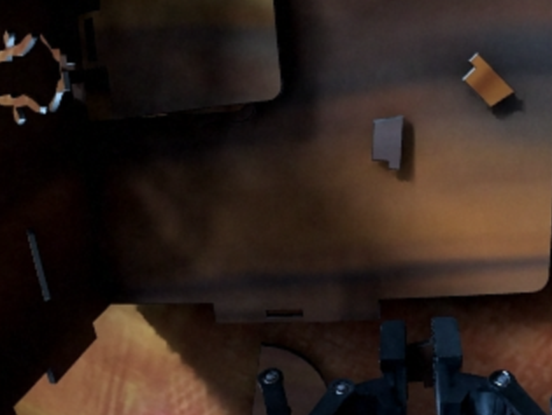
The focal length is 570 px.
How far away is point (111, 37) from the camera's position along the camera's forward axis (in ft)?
0.585

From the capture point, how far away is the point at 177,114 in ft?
0.606

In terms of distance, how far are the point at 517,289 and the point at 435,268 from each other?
0.103 ft

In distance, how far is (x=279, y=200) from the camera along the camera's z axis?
0.193 m

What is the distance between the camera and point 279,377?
0.513 ft

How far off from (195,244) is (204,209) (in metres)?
0.014

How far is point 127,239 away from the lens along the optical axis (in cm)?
20.8

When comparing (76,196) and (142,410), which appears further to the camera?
(142,410)

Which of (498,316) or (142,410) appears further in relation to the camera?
(142,410)

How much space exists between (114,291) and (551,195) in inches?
6.52

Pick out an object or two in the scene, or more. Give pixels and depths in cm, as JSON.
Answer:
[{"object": "flat brown panel", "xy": [160, 6], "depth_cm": 17.3}, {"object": "thin brown panel", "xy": [97, 111], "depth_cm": 19.0}, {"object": "small notched block", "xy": [493, 91], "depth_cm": 16.7}]

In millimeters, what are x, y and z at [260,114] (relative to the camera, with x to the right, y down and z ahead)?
(-6, -31, 186)

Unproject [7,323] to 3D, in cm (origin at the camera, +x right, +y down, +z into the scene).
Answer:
(-8.1, 3.3, 15.5)

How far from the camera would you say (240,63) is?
0.173 metres

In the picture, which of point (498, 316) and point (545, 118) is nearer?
point (545, 118)

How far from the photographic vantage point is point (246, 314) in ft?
0.682

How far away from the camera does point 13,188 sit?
163 millimetres

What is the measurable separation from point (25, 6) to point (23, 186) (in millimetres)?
58
